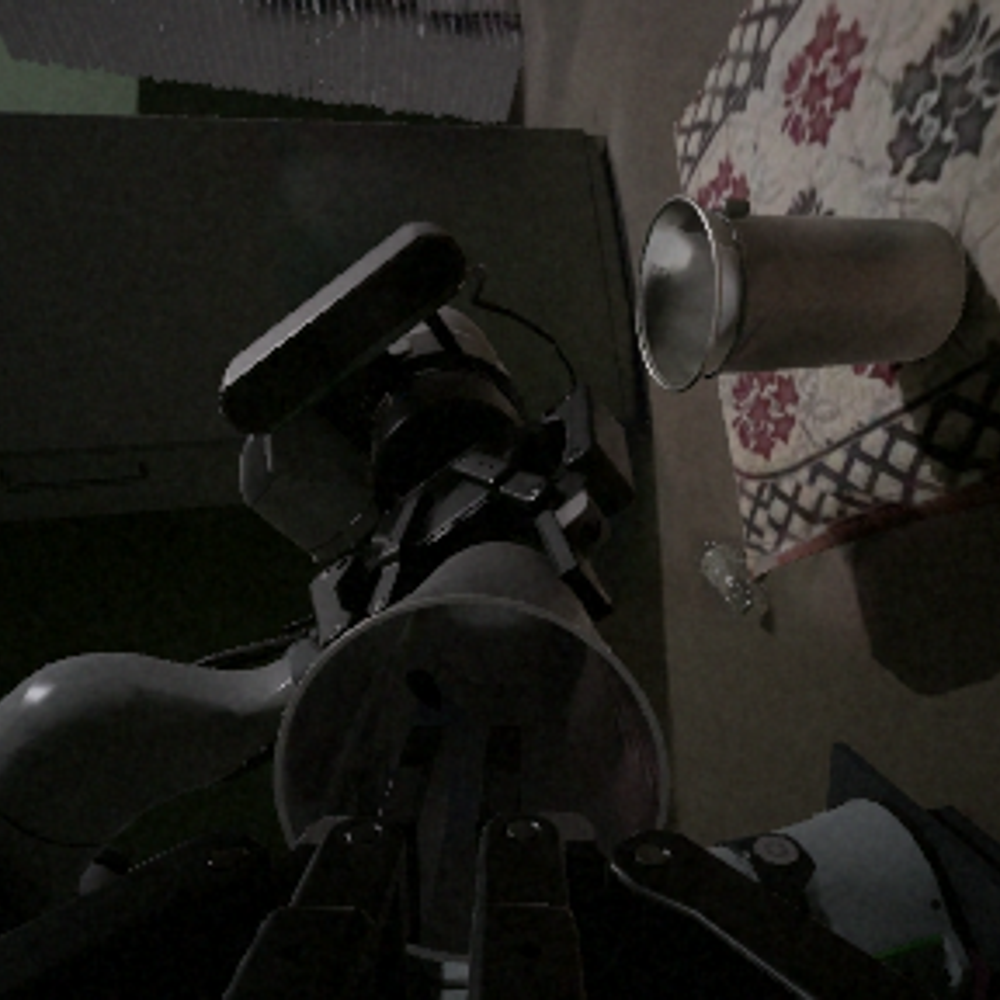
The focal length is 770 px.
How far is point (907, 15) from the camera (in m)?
0.507
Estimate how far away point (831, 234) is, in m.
0.456
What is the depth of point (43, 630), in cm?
156.1
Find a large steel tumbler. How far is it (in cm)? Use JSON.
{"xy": [696, 265], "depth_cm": 51.7}
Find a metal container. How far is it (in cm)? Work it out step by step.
Location: (862, 303)
Endpoints: (834, 367), (837, 215)
Size in the image = √((837 − 834)² + (367 − 215)²) = 152 px
Real size ≈ 9.1 cm
Distance = focal length × real size ÷ size in the image = 770 × 9.1 ÷ 152 = 46.1 cm
